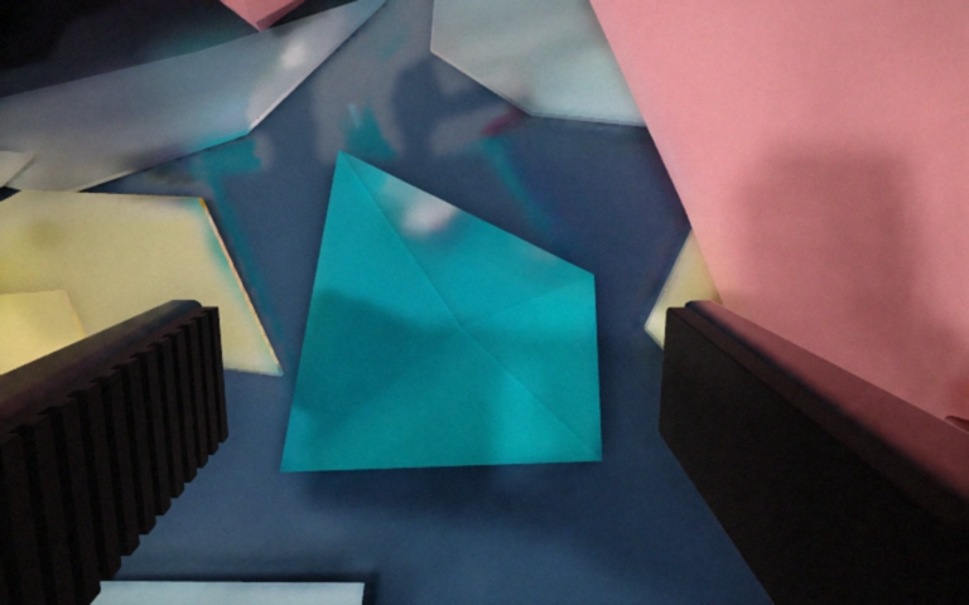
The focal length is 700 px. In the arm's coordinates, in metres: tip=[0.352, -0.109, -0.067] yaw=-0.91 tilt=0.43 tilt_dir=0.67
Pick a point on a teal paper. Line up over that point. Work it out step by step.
Teal paper: pixel (472, 340)
Where the gripper would land: (449, 368)
Error right in the picture ≈ 0.005 m
Error up in the picture ≈ 0.005 m
Picture right, in the arm's axes = (cos(yaw), sin(yaw)) = (cos(-0.91), sin(-0.91)) = (0.614, -0.790)
Picture up, in the arm's axes = (-sin(yaw), cos(yaw)) = (0.790, 0.614)
Move = error right * picture right + error up * picture up = 0.005 * (0.614, -0.790) + 0.005 * (0.790, 0.614) = (0.007, -0.001) m
Target = tip + move = (0.352, -0.109) + (0.007, -0.001) = (0.359, -0.110) m
Length of the move = sqrt(0.007^2 + (-0.001)^2) = 0.007 m
Lined up before the move (within 0.02 m)? 0.007 < 0.02, so yes
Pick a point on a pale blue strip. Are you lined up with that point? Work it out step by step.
Pale blue strip: pixel (131, 135)
Where the gripper would land: (449, 368)
Error right in the picture ≈ -0.064 m
Error up in the picture ≈ 0.048 m
Picture right, in the arm's axes = (cos(yaw), sin(yaw)) = (cos(-0.91), sin(-0.91)) = (0.614, -0.790)
Picture up, in the arm's axes = (-sin(yaw), cos(yaw)) = (0.790, 0.614)
Move = error right * picture right + error up * picture up = -0.064 * (0.614, -0.790) + 0.048 * (0.790, 0.614) = (-0.001, 0.080) m
Target = tip + move = (0.352, -0.109) + (-0.001, 0.080) = (0.351, -0.029) m
Length of the move = sqrt((-0.001)^2 + 0.080^2) = 0.080 m
Lined up (within 0.02 m)? 0.080 >= 0.02, so no
